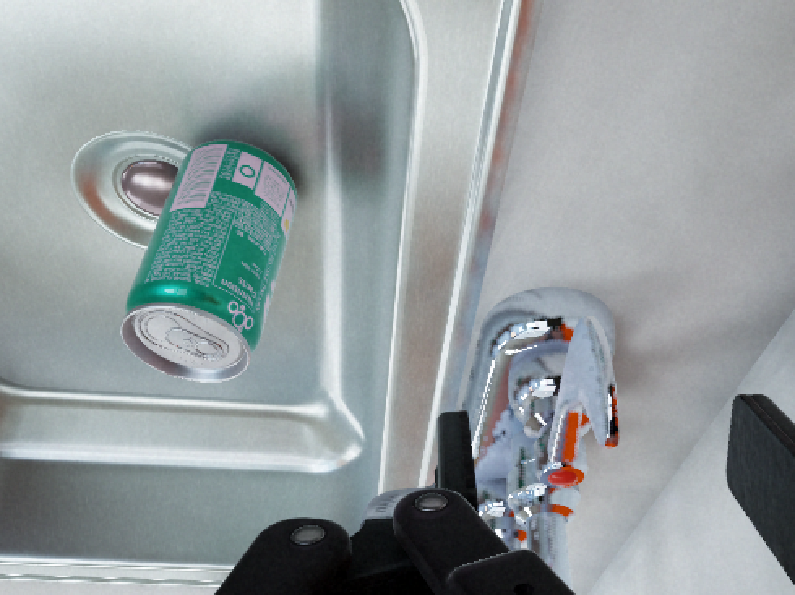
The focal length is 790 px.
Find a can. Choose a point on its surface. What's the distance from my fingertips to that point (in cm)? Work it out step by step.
Where the fingertips would meet: at (596, 435), depth ≈ 17.0 cm
Can: at (223, 297), depth ≈ 32.4 cm
Ahead = object depth − fingertip depth = 32.4 − 17.0 = 15.4 cm
Right of the fingertips ≈ -12.5 cm
Down from the fingertips ≈ -4.7 cm
Total distance = √(ahead² + right² + down²) = √(15.4² + (-12.5)² + (-4.7)²) = 20.4 cm
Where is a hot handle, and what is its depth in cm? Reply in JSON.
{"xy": [565, 402], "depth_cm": 24.6}
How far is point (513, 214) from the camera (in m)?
0.270
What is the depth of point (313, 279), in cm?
45.1
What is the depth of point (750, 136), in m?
0.245
